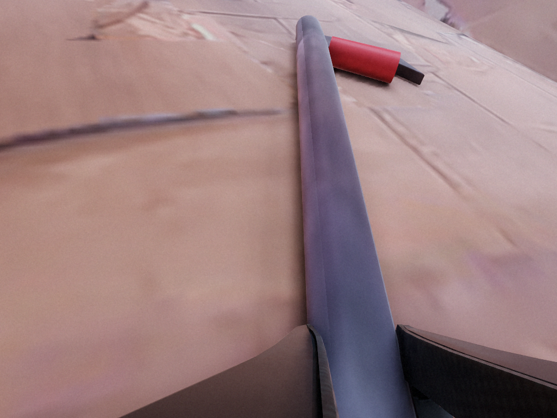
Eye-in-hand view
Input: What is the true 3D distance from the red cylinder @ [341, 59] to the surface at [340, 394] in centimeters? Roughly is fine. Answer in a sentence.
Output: The straight-line distance between the red cylinder @ [341, 59] and the surface at [340, 394] is 21 centimetres.
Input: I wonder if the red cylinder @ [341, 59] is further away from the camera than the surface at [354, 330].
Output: yes
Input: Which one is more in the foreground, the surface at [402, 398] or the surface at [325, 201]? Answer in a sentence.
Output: Checking the surface at [402, 398] against the surface at [325, 201], the one with less depth is the surface at [402, 398].
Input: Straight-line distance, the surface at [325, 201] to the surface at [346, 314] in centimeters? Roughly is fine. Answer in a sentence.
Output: The vector from the surface at [325, 201] to the surface at [346, 314] has a length of 4 centimetres.
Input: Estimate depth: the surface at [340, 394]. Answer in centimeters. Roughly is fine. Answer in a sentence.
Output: The estimated depth of the surface at [340, 394] from the camera is 6 centimetres.
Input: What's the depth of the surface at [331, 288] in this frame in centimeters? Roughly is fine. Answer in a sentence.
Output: From the lens, the surface at [331, 288] is about 8 centimetres away.
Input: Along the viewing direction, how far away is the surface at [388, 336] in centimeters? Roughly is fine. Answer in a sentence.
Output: In this image, the depth of the surface at [388, 336] is roughly 7 centimetres.
